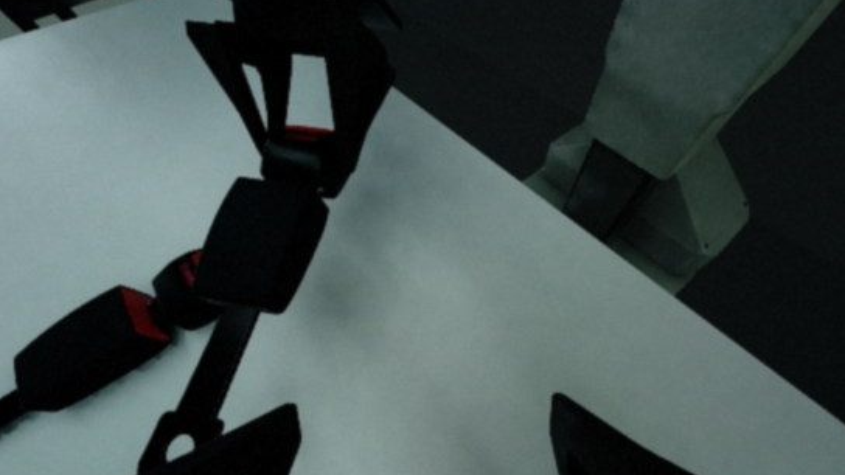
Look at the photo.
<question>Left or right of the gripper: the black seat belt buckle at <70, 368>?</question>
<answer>Left.</answer>
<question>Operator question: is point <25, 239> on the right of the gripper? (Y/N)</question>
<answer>N.</answer>
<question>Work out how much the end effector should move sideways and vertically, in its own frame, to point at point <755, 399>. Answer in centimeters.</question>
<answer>Right: 20.9 centimeters, down: 7.8 centimeters.</answer>
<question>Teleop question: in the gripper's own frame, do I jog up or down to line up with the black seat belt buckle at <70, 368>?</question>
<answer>Down.</answer>
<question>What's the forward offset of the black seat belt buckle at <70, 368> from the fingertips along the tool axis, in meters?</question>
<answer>0.091 meters.</answer>
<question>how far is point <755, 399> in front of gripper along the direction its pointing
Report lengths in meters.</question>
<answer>0.101 meters.</answer>
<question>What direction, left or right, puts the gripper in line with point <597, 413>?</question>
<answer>Right.</answer>
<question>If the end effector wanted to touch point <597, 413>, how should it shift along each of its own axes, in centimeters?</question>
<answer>Right: 10.1 centimeters, down: 8.4 centimeters, forward: 9.5 centimeters.</answer>
